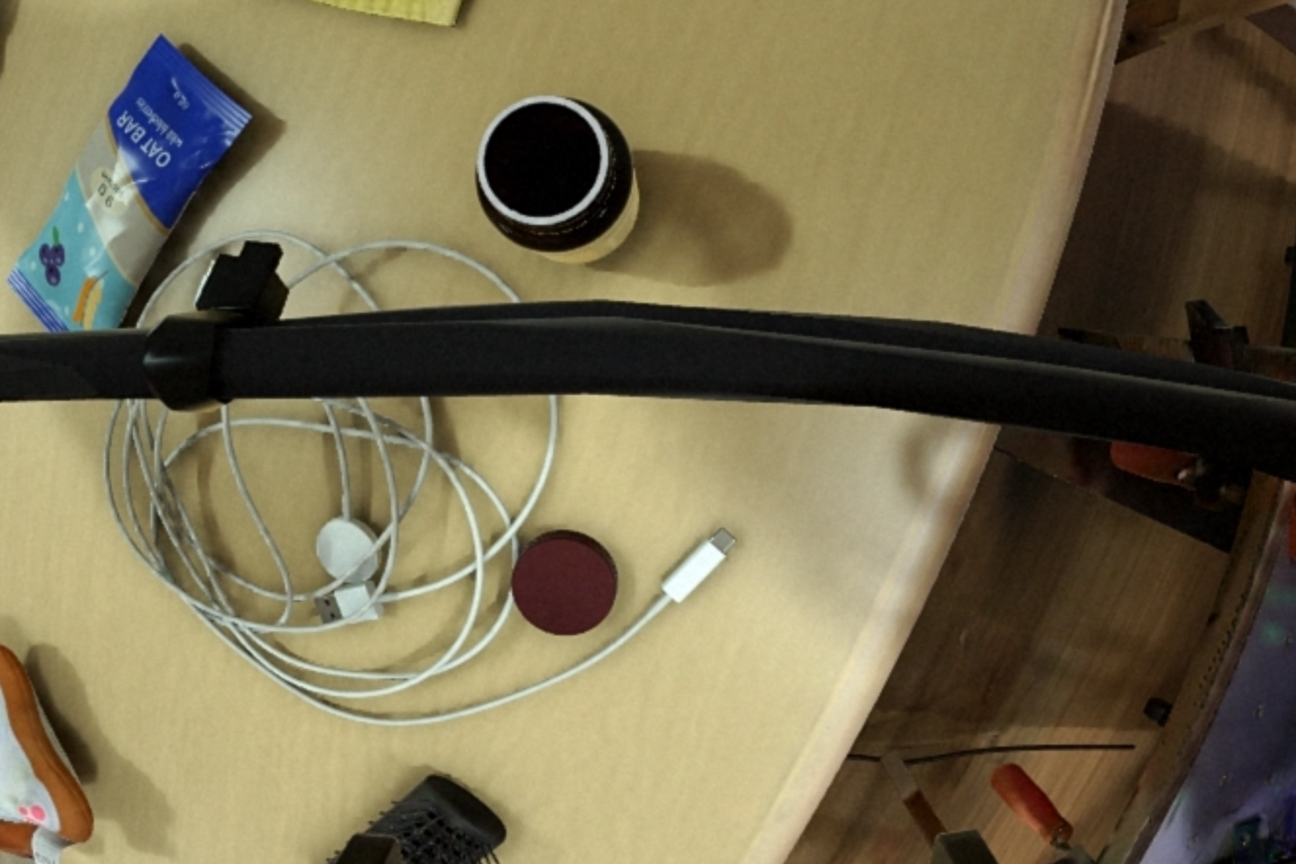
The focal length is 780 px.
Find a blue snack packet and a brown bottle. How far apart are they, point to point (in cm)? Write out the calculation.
Blue snack packet: pixel (100, 206), depth ~ 26.5 cm
Brown bottle: pixel (538, 151), depth ~ 27.1 cm
Gap in the image plane ~ 18.9 cm
Depth gap = 27.1 - 26.5 = 0.6 cm
Distance = sqrt(gap in the image plane**2 + depth gap**2) = sqrt(18.9**2 + 0.6**2) = 18.9 cm
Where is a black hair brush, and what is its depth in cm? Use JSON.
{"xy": [431, 851], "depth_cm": 28.2}
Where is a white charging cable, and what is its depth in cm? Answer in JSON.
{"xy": [403, 511], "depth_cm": 27.9}
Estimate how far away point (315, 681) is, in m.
0.302
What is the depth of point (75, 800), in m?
0.265
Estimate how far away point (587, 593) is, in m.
0.285
